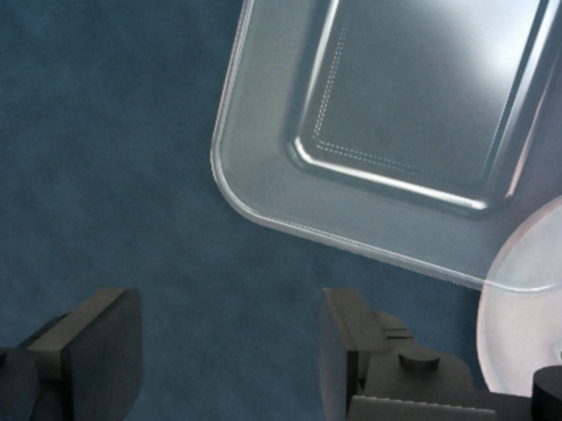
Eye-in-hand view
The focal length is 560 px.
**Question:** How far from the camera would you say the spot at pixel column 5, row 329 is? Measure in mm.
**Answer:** About 244 mm from the camera.

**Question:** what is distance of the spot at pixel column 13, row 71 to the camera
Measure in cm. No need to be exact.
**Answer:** Somewhere near 23 cm.

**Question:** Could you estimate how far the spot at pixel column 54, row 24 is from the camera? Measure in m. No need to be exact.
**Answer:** 0.22 m or so.

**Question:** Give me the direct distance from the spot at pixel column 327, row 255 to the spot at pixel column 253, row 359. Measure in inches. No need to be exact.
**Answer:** ~2 in

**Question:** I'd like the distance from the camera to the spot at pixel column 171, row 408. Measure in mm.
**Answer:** I'd estimate 236 mm.

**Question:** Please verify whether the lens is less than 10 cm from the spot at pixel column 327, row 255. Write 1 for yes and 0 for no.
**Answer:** 0

